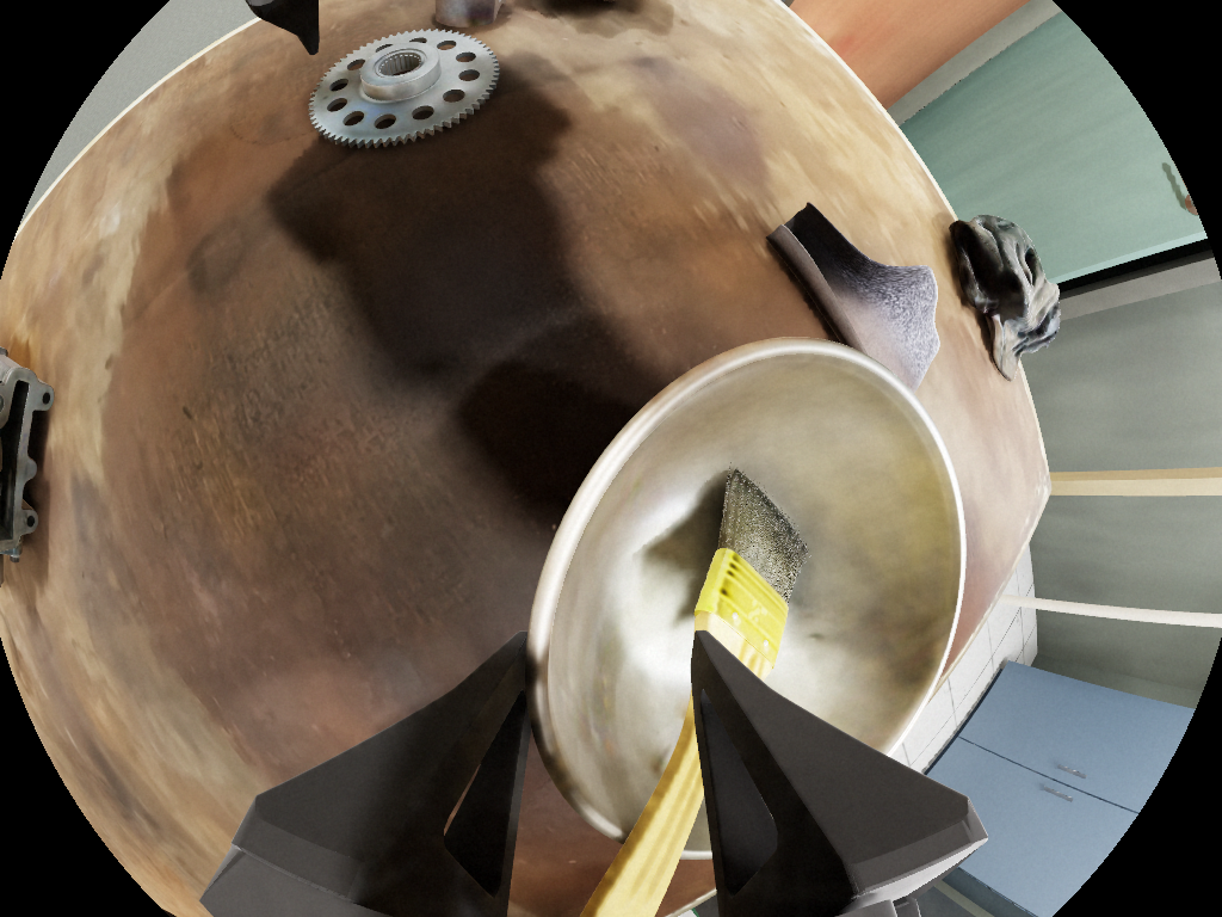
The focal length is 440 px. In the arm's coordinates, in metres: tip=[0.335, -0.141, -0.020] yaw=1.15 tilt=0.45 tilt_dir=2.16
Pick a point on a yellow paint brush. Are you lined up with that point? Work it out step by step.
Yellow paint brush: at (761, 583)
Going straight down, the gripper lands at: (580, 601)
Error right in the picture ≈ 0.068 m
Error up in the picture ≈ 0.002 m
Picture right, in the arm's axes = (cos(yaw), sin(yaw)) = (cos(1.15), sin(1.15)) = (0.408, 0.913)
Picture up, in the arm's axes = (-sin(yaw), cos(yaw)) = (-0.913, 0.408)
Move = error right × picture right + error up × picture up = 0.068 × (0.408, 0.913) + 0.002 × (-0.913, 0.408) = (0.026, 0.063) m
Goal = tip + move = (0.335, -0.141) + (0.026, 0.063) = (0.361, -0.078) m
Distance to move = √(0.026² + 0.063²) = 0.068 m
Lined up (within 0.02 m)? 0.068 ≥ 0.02, so no
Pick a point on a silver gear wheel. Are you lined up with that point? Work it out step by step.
Silver gear wheel: at (429, 88)
Going straight down, the gripper lands at: (580, 601)
Error right in the picture ≈ -0.078 m
Error up in the picture ≈ 0.240 m
Picture right, in the arm's axes = (cos(yaw), sin(yaw)) = (cos(1.15), sin(1.15)) = (0.408, 0.913)
Picture up, in the arm's axes = (-sin(yaw), cos(yaw)) = (-0.913, 0.408)
Move = error right × picture right + error up × picture up = -0.078 × (0.408, 0.913) + 0.240 × (-0.913, 0.408) = (-0.251, 0.027) m
Goal = tip + move = (0.335, -0.141) + (-0.251, 0.027) = (0.084, -0.114) m
Distance to move = √((-0.251)² + 0.027²) = 0.252 m
Lined up (within 0.02 m)? 0.252 ≥ 0.02, so no
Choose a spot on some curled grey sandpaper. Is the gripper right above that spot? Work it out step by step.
Curled grey sandpaper: at (856, 314)
Going straight down, the gripper lands at: (580, 601)
Error right in the picture ≈ 0.157 m
Error up in the picture ≈ 0.129 m
Picture right, in the arm's axes = (cos(yaw), sin(yaw)) = (cos(1.15), sin(1.15)) = (0.408, 0.913)
Picture up, in the arm's axes = (-sin(yaw), cos(yaw)) = (-0.913, 0.408)
Move = error right × picture right + error up × picture up = 0.157 × (0.408, 0.913) + 0.129 × (-0.913, 0.408) = (-0.054, 0.196) m
Goal = tip + move = (0.335, -0.141) + (-0.054, 0.196) = (0.281, 0.055) m
Distance to move = √((-0.054)² + 0.196²) = 0.203 m
Lined up (within 0.02 m)? 0.203 ≥ 0.02, so no
